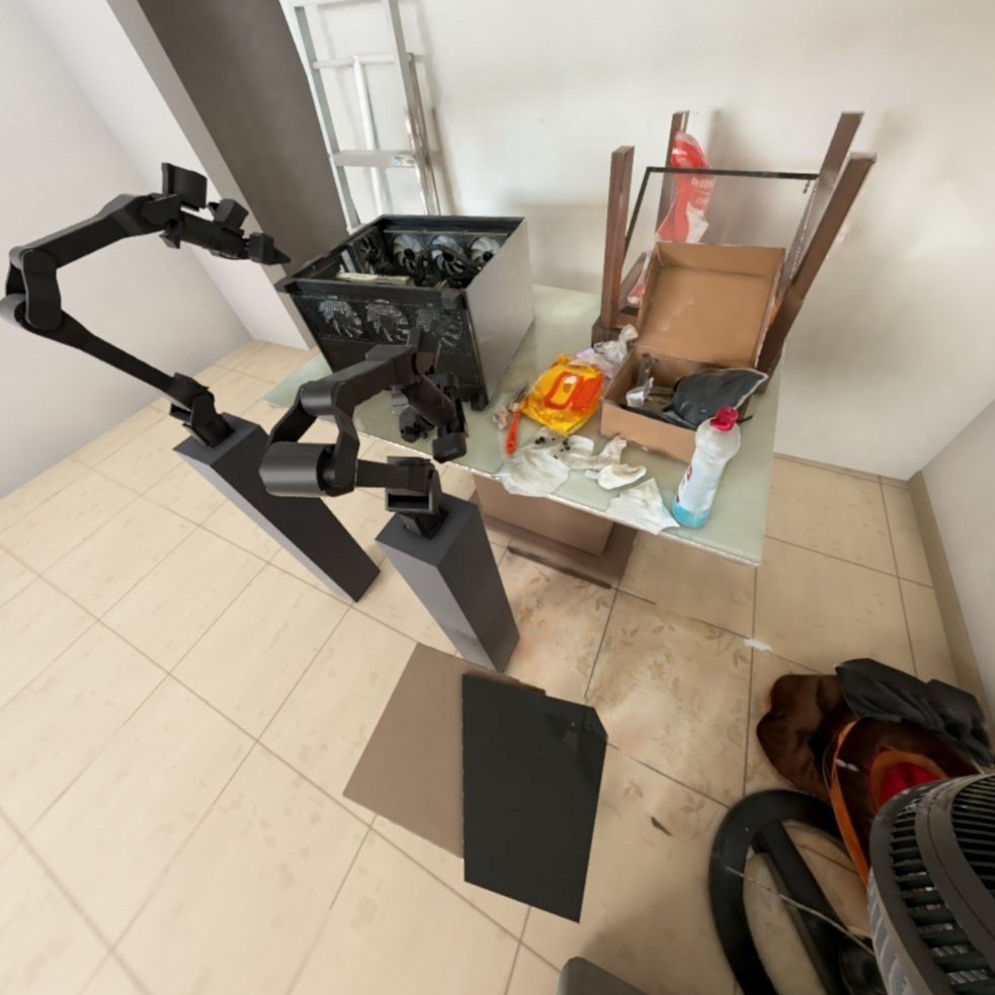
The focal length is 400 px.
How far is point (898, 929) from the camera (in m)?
0.255
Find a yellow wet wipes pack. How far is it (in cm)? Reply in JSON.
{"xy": [574, 387], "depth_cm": 90.7}
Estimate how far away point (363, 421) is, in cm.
94.5
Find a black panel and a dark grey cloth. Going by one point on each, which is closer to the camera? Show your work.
Black panel: pixel (529, 752), depth ≈ 79.2 cm
Dark grey cloth: pixel (865, 689), depth ≈ 106.7 cm
Comparison: 79.2 < 106.7
Closer: black panel
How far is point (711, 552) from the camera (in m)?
0.673
